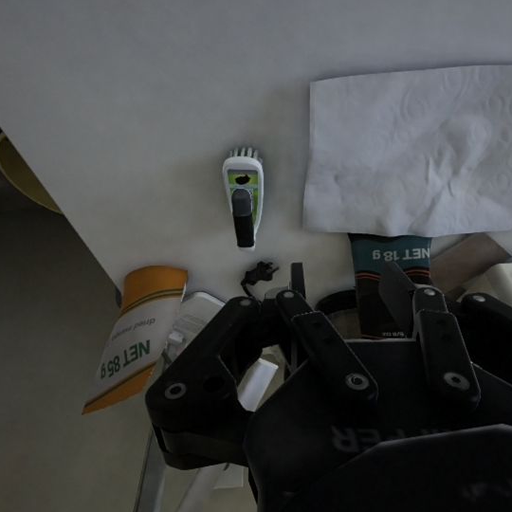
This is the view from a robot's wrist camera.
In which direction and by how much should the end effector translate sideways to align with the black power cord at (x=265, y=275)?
left 0.066 meters
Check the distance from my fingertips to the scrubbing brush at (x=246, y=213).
0.134 meters
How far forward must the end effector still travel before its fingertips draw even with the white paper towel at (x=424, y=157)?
0.167 meters
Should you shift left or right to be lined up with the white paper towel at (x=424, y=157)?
right
